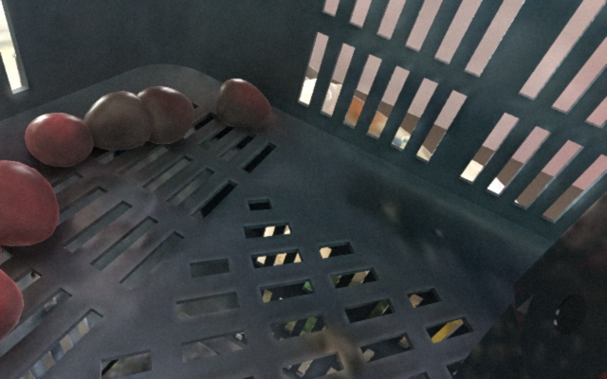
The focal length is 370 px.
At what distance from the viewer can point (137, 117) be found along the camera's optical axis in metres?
0.160

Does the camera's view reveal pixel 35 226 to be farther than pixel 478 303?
No

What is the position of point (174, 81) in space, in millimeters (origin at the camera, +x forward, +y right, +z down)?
(219, -77, -64)

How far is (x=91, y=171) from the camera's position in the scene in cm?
15.5

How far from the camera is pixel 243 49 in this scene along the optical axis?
212 millimetres

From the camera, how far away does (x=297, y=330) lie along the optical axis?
34.1 centimetres

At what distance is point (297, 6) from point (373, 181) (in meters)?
0.097

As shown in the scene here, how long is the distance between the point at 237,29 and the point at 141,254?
13.6cm

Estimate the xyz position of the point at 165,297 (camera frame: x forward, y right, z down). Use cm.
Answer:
(12.6, -4.7, 3.7)

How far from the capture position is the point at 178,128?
171 millimetres

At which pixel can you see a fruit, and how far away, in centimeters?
(118, 113), 15.6 centimeters

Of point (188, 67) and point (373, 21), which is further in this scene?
point (188, 67)

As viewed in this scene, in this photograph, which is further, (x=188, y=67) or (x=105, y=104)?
(x=188, y=67)

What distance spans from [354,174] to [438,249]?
5.6cm

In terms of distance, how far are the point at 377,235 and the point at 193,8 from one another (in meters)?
0.163

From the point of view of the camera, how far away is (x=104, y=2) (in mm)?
179

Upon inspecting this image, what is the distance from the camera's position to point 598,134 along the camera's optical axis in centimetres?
16.0

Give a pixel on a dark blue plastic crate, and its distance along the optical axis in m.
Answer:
(336, 199), 0.181 m

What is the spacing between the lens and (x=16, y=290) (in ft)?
0.331
